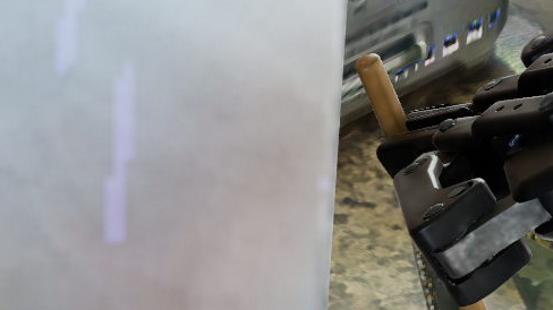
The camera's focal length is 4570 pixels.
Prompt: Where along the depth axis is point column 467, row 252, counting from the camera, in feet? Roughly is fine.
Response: Close to 4 feet.

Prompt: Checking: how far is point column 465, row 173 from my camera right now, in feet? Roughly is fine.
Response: I'd estimate 4 feet.

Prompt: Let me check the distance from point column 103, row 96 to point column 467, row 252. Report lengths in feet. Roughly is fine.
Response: Close to 1 foot.

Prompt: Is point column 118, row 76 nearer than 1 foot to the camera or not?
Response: No.

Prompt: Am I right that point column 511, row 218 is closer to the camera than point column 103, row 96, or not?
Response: No.

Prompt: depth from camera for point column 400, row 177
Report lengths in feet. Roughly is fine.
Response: The camera is 4 feet from point column 400, row 177.

